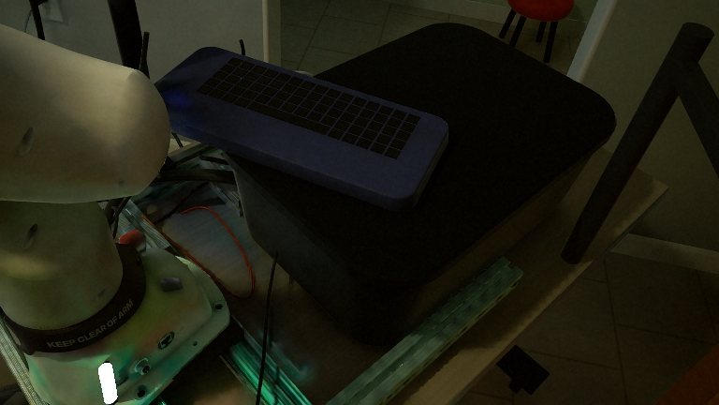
- Camera-to-pixel <180, 272> range?
- 0.657 m.
- Which is closest to the camera between the keyboard at pixel <290, 134> and the black box at pixel <400, 272>?
- The black box.
- Pixel <717, 374> or pixel <558, 404>, farther from camera?
- Pixel <558, 404>.
- Depth estimate for pixel <412, 125>, please.
- 0.733 m.
- How far is pixel <580, 159> from the black box at pixel <400, 272>?
- 0.333 m.
- Please report how much more distance separates the camera from pixel <580, 159> than from pixel <137, 263>.
- 0.161 m.
